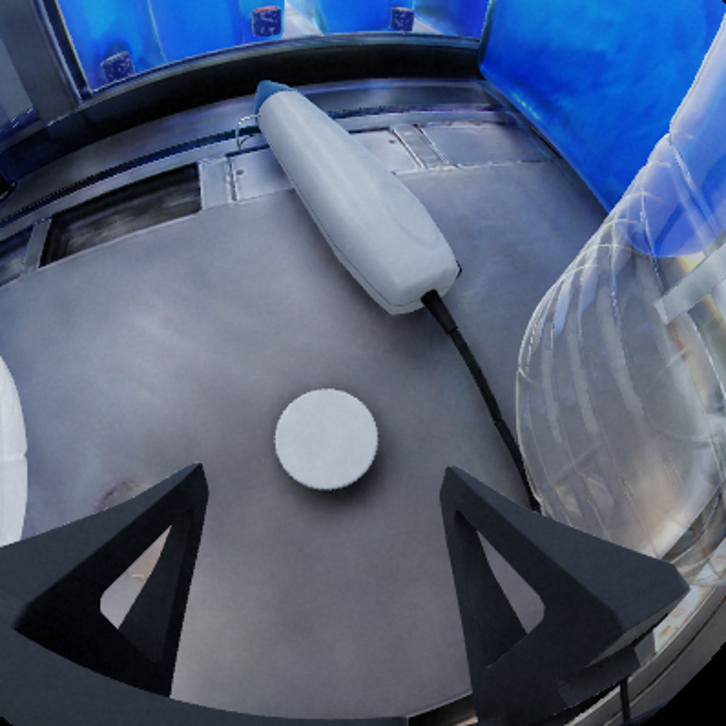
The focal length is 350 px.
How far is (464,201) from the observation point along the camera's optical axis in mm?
233

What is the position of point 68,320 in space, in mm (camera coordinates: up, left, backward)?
(22, 191, -171)

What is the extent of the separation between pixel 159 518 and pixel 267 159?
0.27 m

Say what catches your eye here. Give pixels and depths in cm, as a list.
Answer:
- black power cord (462, 343): 16.3 cm
- white bottle cap (312, 436): 15.2 cm

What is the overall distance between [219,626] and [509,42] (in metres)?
0.52

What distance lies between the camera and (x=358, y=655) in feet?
0.42

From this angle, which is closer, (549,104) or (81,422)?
(81,422)

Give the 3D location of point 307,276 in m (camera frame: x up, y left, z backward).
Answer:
(0.050, 0.032, -0.197)

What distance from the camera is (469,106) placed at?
298mm

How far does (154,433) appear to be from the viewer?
0.15 m

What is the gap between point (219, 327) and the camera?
7.09 inches

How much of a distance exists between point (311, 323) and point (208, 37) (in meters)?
0.41

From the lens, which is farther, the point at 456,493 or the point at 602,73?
the point at 602,73

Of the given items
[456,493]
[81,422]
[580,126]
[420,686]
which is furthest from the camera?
[580,126]

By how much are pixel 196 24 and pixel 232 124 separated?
0.20 meters

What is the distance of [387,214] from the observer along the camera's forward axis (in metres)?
0.16

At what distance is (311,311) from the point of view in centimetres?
18.9

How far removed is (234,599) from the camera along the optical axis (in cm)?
13.2
